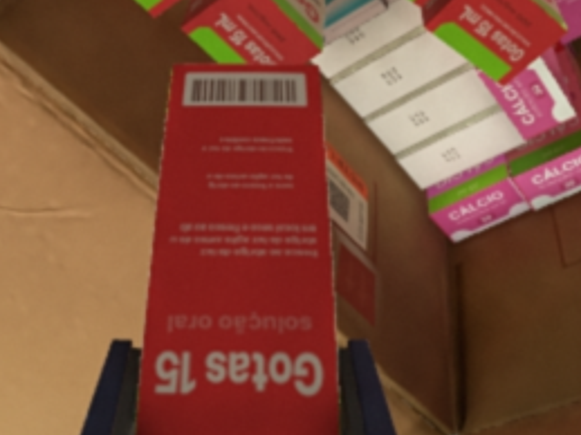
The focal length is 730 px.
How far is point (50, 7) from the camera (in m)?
0.231
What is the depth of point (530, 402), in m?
0.355
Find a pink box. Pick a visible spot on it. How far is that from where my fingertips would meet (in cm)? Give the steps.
Where the fingertips would meet: at (239, 400), depth ~ 13.6 cm
Pink box: at (478, 202), depth ~ 42.2 cm
Forward = object depth - fingertip depth = 42.2 - 13.6 = 28.6 cm
Right of the fingertips ~ 14.2 cm
Down from the fingertips ~ -8.2 cm
Straight-line distance = sqrt(forward**2 + right**2 + down**2) = sqrt(28.6**2 + 14.2**2 + (-8.2)**2) = 33.0 cm
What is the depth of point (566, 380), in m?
0.346
